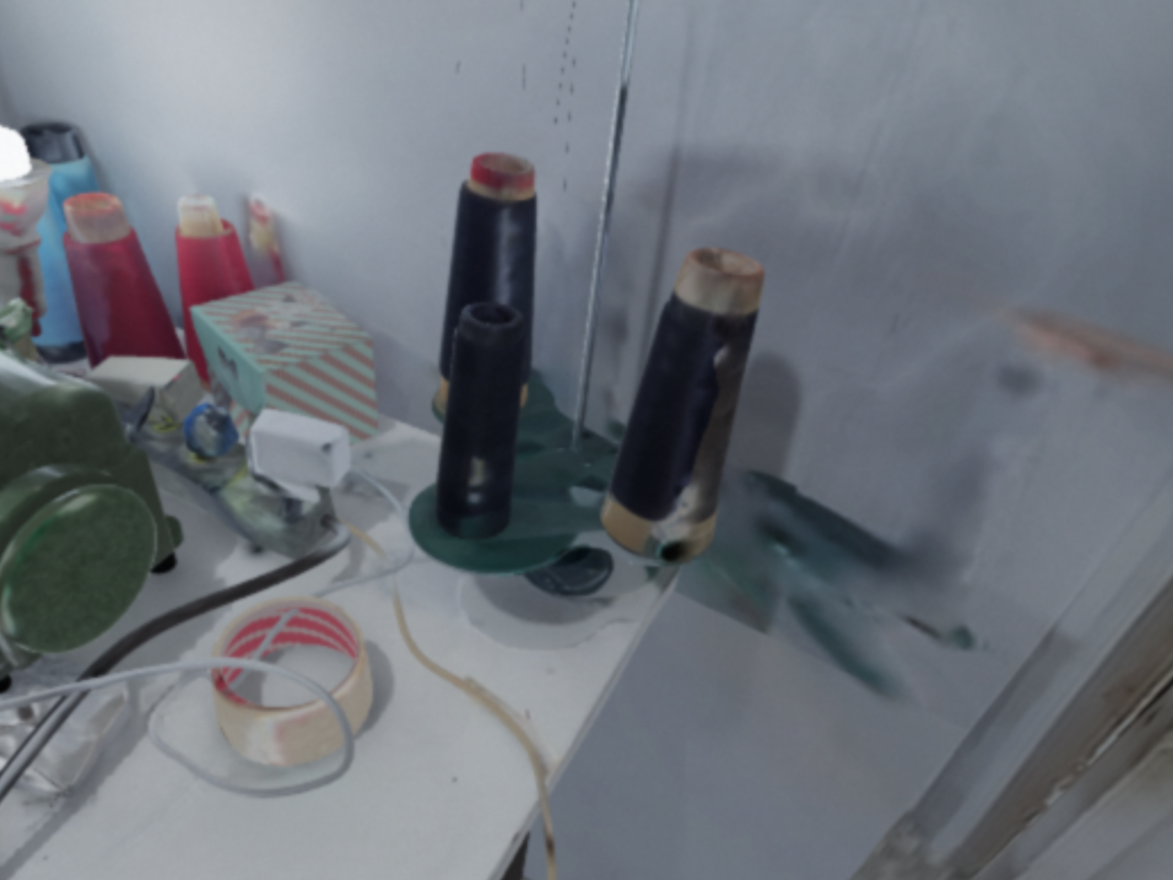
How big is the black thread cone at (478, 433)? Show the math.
Real size ≈ 14.0 cm
Endpoints: (469, 538), (491, 302)
Size in the image = √((491 - 469)² + (538 - 302)²) = 237 px
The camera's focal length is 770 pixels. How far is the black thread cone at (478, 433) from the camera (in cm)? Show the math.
Depth = focal length × real size / size in the image = 770 × 14.0 / 237 = 45.5 cm
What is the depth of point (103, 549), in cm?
43.5
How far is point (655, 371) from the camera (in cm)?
41.2
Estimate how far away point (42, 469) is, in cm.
41.4
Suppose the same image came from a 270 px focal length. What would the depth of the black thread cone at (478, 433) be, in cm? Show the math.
Depth = focal length × real size / size in the image = 270 × 14.0 / 237 = 15.9 cm
